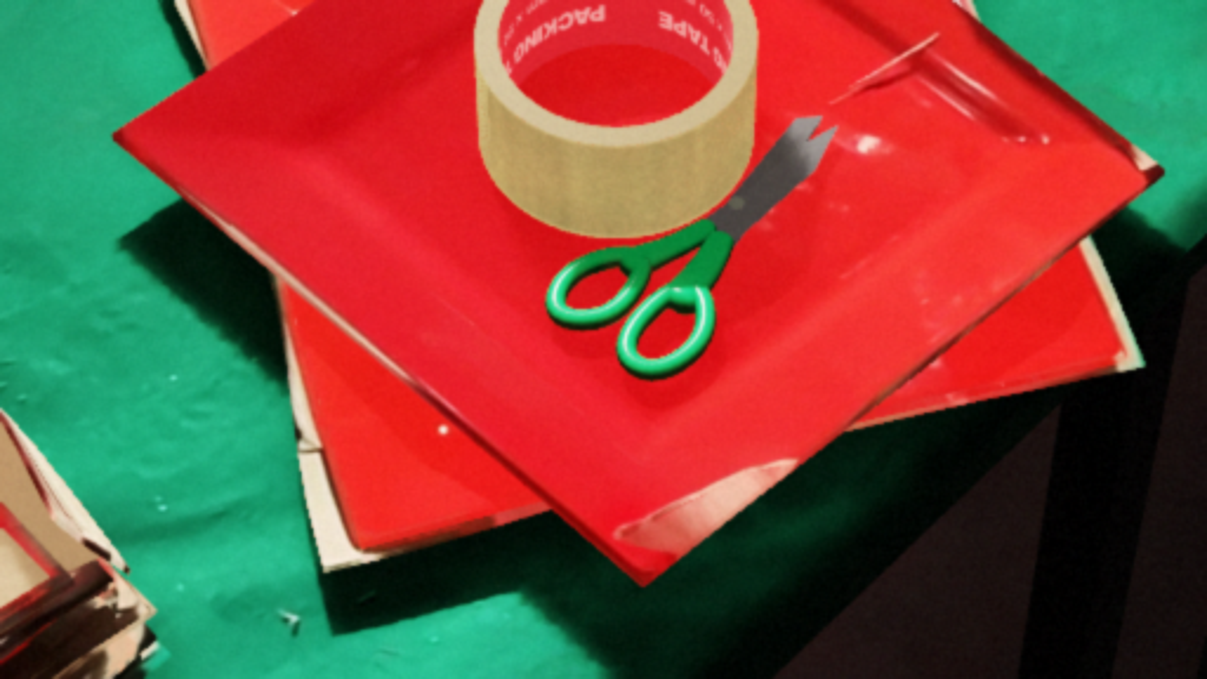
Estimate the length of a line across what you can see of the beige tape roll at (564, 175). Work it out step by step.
Physical size ≈ 8.9 cm
Edges: (479, 119), (753, 119)
Size in pixels = 753 - 479 = 274 px
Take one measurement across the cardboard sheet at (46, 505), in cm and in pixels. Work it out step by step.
Physical size ≈ 1.7 cm
Edges: (23, 524), (68, 488)
Size in pixels = √((68 - 23)² + (524 - 488)²) = 58 px
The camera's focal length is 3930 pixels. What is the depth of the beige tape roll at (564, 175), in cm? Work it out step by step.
Distance from the camera = focal length · physical size / size in pixels = 3930 · 8.9 / 274 = 127.7 cm
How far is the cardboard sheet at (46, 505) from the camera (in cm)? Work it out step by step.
Distance from the camera = focal length · physical size / size in pixels = 3930 · 1.7 / 58 = 115.2 cm
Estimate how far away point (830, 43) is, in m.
1.321
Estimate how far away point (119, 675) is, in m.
1.174
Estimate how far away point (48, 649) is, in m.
1.137
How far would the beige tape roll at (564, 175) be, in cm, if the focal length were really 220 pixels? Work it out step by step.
Distance from the camera = focal length · physical size / size in pixels = 220 · 8.9 / 274 = 7.1 cm
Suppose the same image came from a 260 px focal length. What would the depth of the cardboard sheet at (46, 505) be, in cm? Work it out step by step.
Distance from the camera = focal length · physical size / size in pixels = 260 · 1.7 / 58 = 7.6 cm
